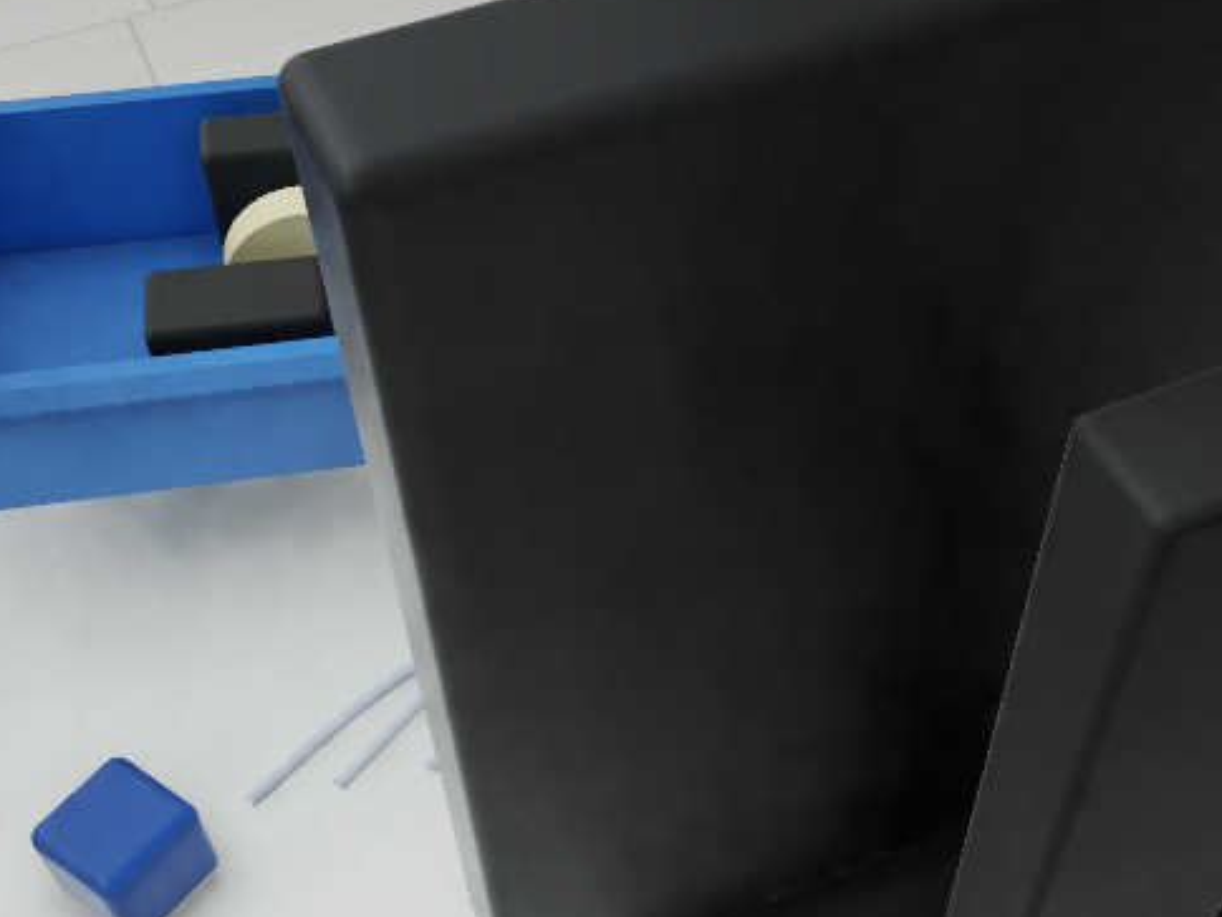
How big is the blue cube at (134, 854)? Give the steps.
Real span ≈ 5.6 cm
Edge pixels: (73, 793), (181, 901)
Span in the image = √((181 − 73)² + (901 − 793)²) = 153 px
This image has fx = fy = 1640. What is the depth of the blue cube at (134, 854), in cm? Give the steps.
Distance from the camera = focal length × real span / span in the image = 1640 × 5.6 / 153 = 60.0 cm
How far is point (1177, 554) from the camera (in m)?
0.324
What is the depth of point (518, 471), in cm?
34.1
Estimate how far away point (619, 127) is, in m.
0.286
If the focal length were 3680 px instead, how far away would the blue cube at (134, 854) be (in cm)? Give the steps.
Distance from the camera = focal length × real span / span in the image = 3680 × 5.6 / 153 = 134.7 cm
